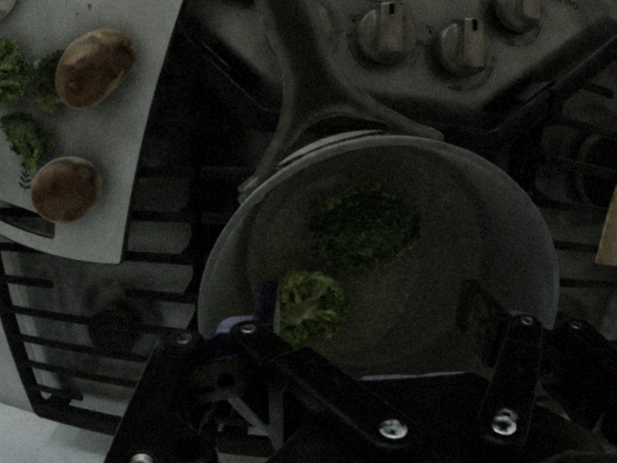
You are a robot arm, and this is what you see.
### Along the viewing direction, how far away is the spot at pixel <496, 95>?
286 millimeters

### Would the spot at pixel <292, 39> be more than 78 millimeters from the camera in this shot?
yes

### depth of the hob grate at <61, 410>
358 millimeters

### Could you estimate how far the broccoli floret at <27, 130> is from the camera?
235 millimeters

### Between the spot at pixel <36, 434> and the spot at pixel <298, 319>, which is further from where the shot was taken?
the spot at pixel <36, 434>

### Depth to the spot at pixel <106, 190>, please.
273 millimeters

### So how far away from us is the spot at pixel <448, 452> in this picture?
68 millimeters

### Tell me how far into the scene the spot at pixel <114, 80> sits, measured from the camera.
223 millimeters

